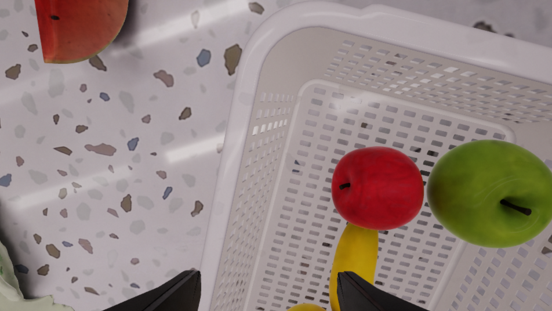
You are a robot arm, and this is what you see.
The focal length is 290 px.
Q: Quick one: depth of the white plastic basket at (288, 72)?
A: 195 mm.
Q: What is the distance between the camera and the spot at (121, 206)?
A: 299 mm.
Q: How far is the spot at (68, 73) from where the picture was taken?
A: 267 mm.
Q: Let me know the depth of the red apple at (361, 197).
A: 204 mm.
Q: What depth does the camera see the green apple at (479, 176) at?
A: 193 mm.
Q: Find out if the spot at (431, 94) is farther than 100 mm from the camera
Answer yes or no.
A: Yes.
